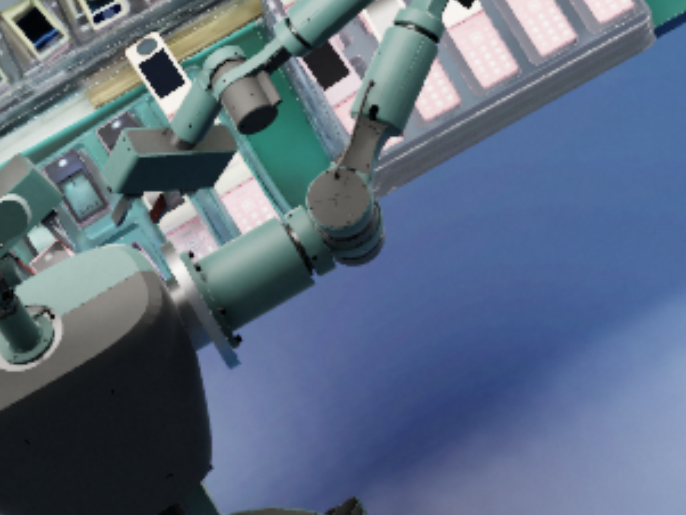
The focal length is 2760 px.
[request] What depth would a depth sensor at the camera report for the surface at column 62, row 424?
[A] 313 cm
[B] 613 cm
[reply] A
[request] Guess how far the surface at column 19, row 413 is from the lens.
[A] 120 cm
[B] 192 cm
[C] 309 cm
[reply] C
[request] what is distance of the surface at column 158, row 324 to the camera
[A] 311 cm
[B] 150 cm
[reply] A
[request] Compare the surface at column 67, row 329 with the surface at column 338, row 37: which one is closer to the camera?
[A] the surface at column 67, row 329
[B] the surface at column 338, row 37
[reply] A
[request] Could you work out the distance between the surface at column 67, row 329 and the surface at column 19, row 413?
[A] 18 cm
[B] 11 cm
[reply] B
